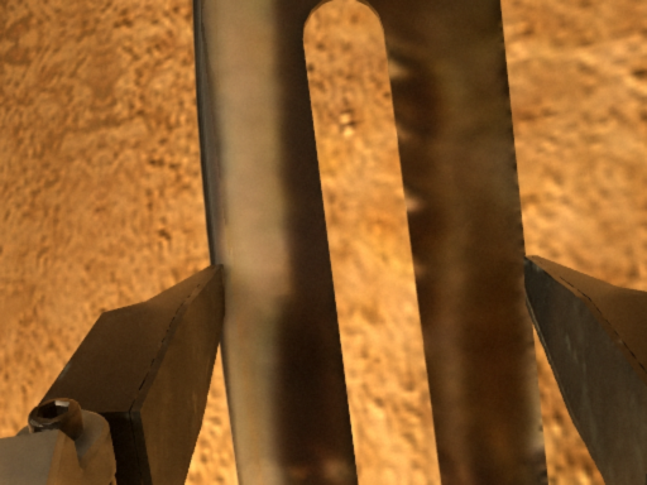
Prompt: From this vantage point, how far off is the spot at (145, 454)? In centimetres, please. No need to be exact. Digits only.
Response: 8

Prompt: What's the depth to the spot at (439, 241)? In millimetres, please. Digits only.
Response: 134

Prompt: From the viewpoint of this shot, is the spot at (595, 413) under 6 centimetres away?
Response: nope

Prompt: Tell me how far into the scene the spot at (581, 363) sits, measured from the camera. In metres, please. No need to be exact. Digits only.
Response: 0.10

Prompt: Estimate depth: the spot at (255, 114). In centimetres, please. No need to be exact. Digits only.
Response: 14

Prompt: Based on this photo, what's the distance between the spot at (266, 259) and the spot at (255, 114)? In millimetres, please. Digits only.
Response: 28

